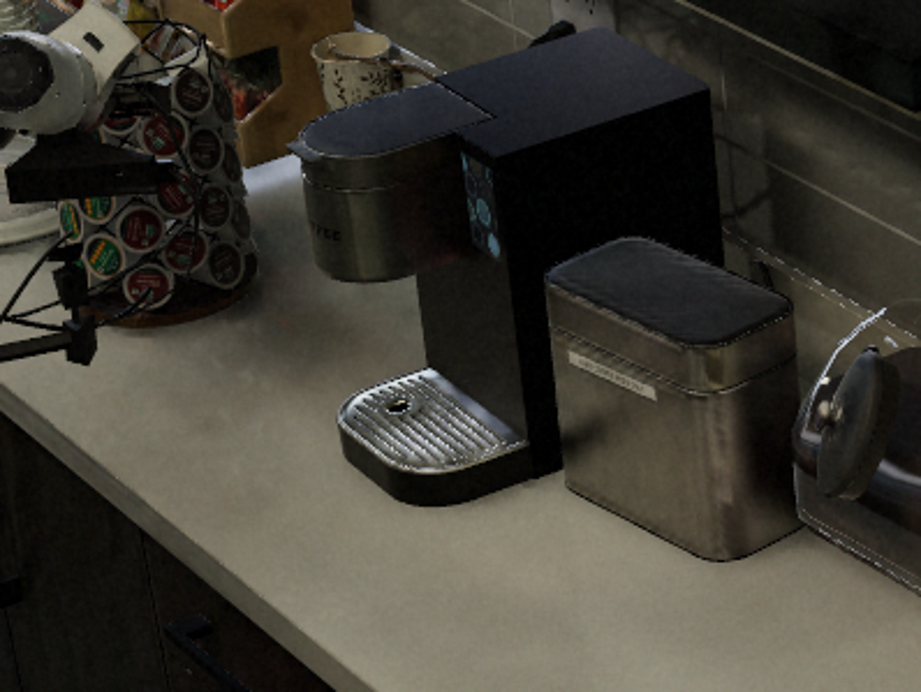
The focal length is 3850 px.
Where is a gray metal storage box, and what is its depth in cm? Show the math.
Pixel: (723, 380)
Edges: (663, 243), (695, 557)
Size in the image = √((695 − 663)² + (557 − 243)²) = 316 px
Physical size ≈ 29.0 cm
Distance = focal length × physical size ÷ size in the image = 3850 × 29.0 ÷ 316 = 353.3 cm
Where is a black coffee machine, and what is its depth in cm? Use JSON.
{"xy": [498, 135], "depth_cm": 344.4}
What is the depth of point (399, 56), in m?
4.216
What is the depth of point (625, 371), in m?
3.390
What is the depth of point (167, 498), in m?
3.585
